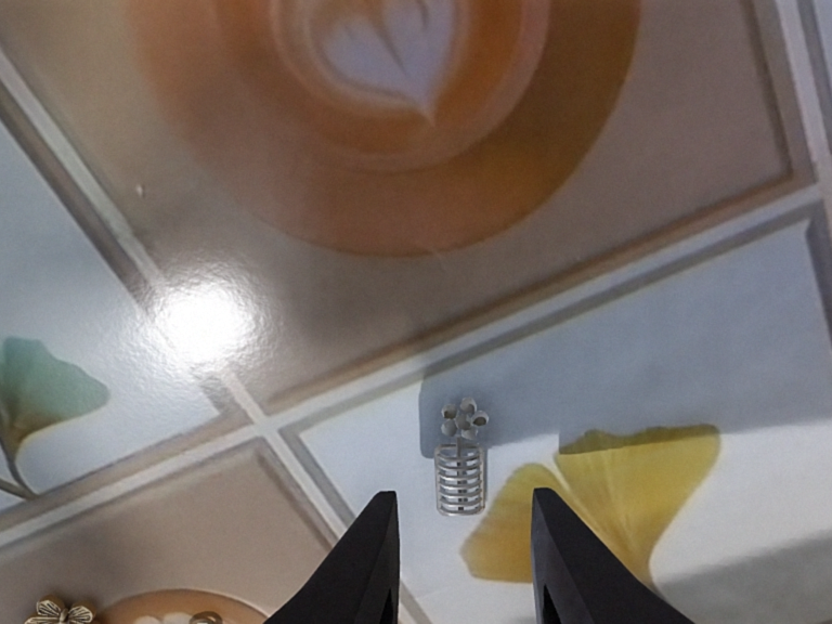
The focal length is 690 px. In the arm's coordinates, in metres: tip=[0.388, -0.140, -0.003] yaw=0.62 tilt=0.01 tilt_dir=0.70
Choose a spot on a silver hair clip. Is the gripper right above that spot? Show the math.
Silver hair clip: pixel (468, 428)
Spot straight below the gripper: (462, 459)
Gap right in the image ≈ 0.001 m
Gap up in the image ≈ 0.009 m
Image right, in the arm's axes = (cos(yaw), sin(yaw)) = (cos(0.62), sin(0.62)) = (0.814, 0.581)
Image up, in the arm's axes = (-sin(yaw), cos(yaw)) = (-0.581, 0.814)
Move = gap right × image right + gap up × image up = 0.001 × (0.814, 0.581) + 0.009 × (-0.581, 0.814) = (-0.004, 0.008) m
Target = tip + move = (0.388, -0.140) + (-0.004, 0.008) = (0.384, -0.132) m
Distance to move = √((-0.004)² + 0.008²) = 0.009 m
Lined up (within 0.02 m)? 0.009 < 0.02, so yes
